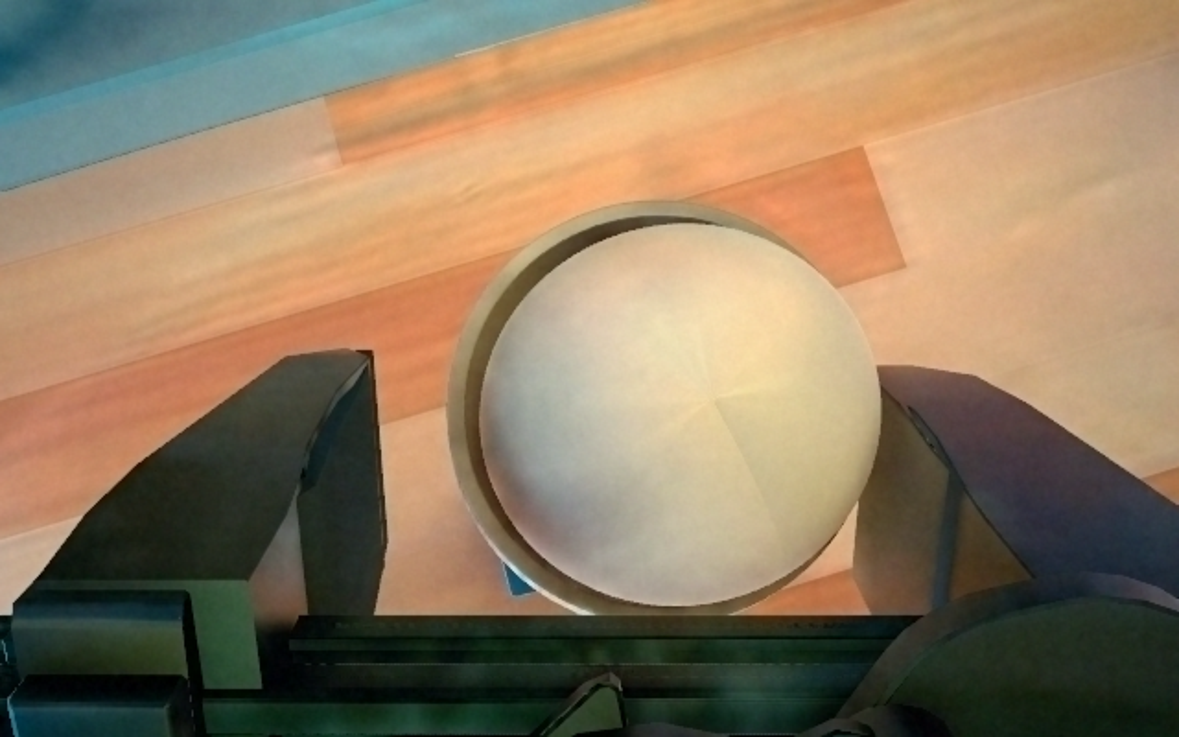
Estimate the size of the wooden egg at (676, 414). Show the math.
Actual span ≈ 3.8 cm
Opposite edges: (478, 414), (880, 414)
Apparent span = 880 - 478 = 402 px
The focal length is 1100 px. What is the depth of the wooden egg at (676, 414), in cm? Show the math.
Distance = focal length * actual span / apparent span = 1100 * 3.8 / 402 = 10.4 cm
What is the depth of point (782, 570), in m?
0.11
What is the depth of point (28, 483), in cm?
24.5
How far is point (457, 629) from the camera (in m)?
0.09
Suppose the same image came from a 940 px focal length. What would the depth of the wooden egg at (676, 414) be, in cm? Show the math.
Distance = focal length * actual span / apparent span = 940 * 3.8 / 402 = 8.9 cm
